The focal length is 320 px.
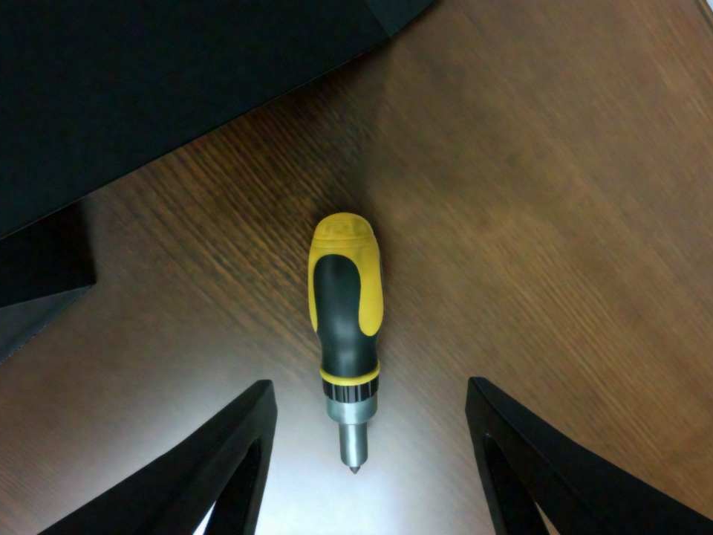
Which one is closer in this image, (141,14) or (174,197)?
(141,14)

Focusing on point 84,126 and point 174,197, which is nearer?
point 84,126

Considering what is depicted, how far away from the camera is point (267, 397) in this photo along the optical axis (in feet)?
0.29

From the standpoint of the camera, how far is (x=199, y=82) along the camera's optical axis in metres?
0.10

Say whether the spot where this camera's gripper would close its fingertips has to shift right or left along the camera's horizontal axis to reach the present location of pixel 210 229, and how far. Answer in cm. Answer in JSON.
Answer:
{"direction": "left", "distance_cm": 6.7}

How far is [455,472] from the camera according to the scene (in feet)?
0.52

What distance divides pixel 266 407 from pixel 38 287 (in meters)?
0.10

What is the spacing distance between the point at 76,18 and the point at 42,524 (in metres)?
0.21

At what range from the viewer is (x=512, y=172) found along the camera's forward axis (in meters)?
0.14

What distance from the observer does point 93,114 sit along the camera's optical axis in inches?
3.28

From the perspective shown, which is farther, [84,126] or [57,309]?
[57,309]

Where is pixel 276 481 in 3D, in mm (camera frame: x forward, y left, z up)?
(154, 39, -104)

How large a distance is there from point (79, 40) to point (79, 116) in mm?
22

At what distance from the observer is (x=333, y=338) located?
0.12 metres

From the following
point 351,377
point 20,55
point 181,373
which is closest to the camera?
point 20,55

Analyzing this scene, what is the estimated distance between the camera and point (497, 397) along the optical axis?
3.04 inches

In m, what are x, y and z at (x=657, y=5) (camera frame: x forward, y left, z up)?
(0.138, -0.132, 0.114)

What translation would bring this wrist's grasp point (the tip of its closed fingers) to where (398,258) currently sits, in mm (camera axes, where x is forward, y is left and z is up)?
(50, -15, 43)

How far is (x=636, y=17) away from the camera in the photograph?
13.8cm

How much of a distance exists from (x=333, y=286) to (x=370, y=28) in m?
0.10

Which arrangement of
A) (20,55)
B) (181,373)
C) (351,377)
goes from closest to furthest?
(20,55) → (351,377) → (181,373)

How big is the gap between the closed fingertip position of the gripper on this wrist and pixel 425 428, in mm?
79

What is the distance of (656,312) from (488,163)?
0.11 m

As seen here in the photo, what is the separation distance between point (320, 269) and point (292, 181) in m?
0.05

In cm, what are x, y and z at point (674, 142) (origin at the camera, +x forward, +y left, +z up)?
(14.6, -14.7, 5.8)

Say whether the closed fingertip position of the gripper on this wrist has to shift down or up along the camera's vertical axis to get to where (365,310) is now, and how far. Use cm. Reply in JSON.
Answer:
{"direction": "up", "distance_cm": 2.3}

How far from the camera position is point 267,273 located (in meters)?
0.14
